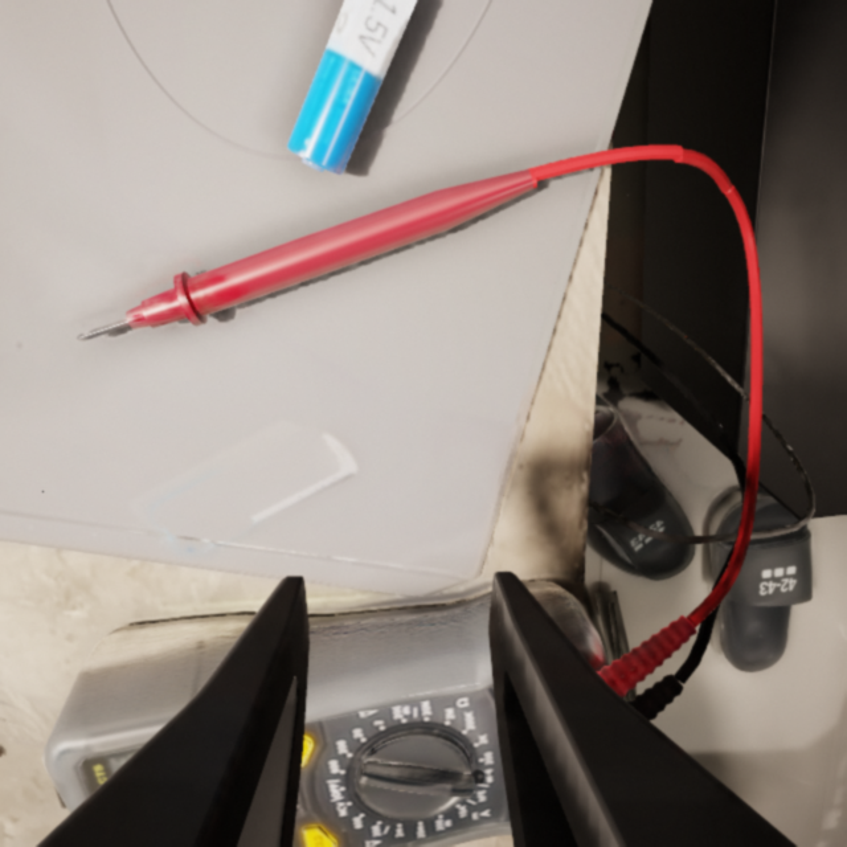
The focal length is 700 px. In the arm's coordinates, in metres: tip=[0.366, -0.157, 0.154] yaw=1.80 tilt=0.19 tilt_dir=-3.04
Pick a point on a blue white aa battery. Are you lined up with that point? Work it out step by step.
Blue white aa battery: pixel (381, 32)
Spot straight below the gripper: (387, 409)
Offset right in the picture: about -0.001 m
Offset up in the picture: about 0.089 m
Picture right, in the arm's axes = (cos(yaw), sin(yaw)) = (cos(1.80), sin(1.80)) = (-0.227, 0.974)
Picture up, in the arm's axes = (-sin(yaw), cos(yaw)) = (-0.974, -0.227)
Move = offset right * picture right + offset up * picture up = -0.001 * (-0.227, 0.974) + 0.089 * (-0.974, -0.227) = (-0.086, -0.021) m
Goal = tip + move = (0.366, -0.157) + (-0.086, -0.021) = (0.280, -0.178) m
Length of the move = sqrt((-0.086)^2 + (-0.021)^2) = 0.089 m
Lined up (within 0.02 m)? 0.089 >= 0.02, so no
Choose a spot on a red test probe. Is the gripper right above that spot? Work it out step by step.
Red test probe: pixel (302, 257)
Spot straight below the gripper: (387, 409)
Offset right in the picture: about -0.020 m
Offset up in the picture: about 0.044 m
Picture right, in the arm's axes = (cos(yaw), sin(yaw)) = (cos(1.80), sin(1.80)) = (-0.227, 0.974)
Picture up, in the arm's axes = (-sin(yaw), cos(yaw)) = (-0.974, -0.227)
Move = offset right * picture right + offset up * picture up = -0.020 * (-0.227, 0.974) + 0.044 * (-0.974, -0.227) = (-0.038, -0.029) m
Goal = tip + move = (0.366, -0.157) + (-0.038, -0.029) = (0.328, -0.186) m
Length of the move = sqrt((-0.038)^2 + (-0.029)^2) = 0.048 m
Lined up (within 0.02 m)? 0.048 >= 0.02, so no
